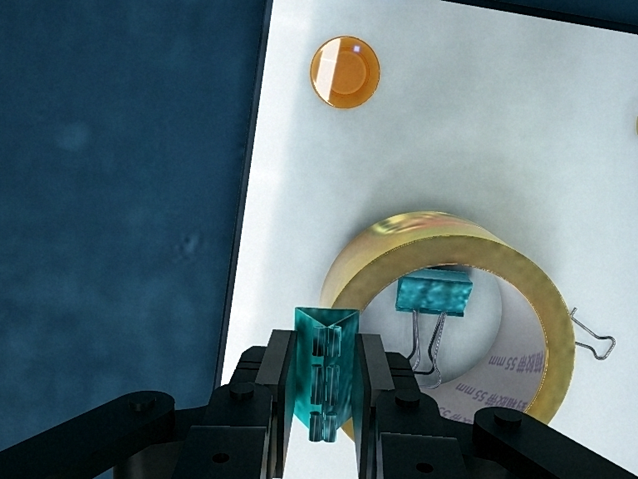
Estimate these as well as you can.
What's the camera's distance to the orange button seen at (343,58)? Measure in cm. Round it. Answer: Roughly 24 cm
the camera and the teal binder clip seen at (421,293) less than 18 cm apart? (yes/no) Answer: No
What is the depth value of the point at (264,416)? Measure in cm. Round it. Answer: Roughly 10 cm
